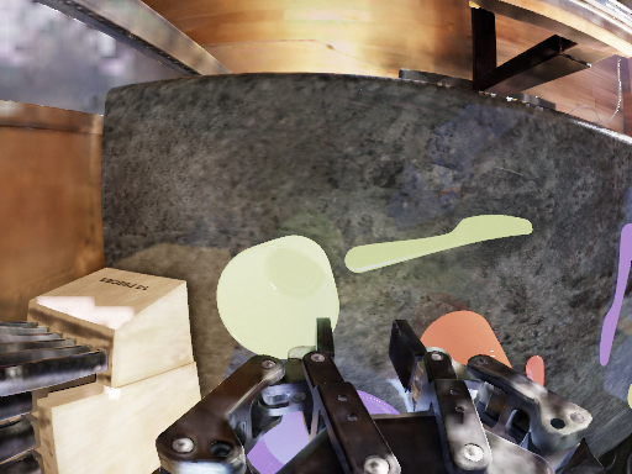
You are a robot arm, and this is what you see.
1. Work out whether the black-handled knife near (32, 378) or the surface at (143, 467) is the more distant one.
The surface at (143, 467)
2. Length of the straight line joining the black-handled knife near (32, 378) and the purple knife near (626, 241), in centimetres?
49.1 cm
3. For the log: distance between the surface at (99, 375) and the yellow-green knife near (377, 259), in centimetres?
22.7 cm
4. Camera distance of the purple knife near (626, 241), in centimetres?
22.9 cm
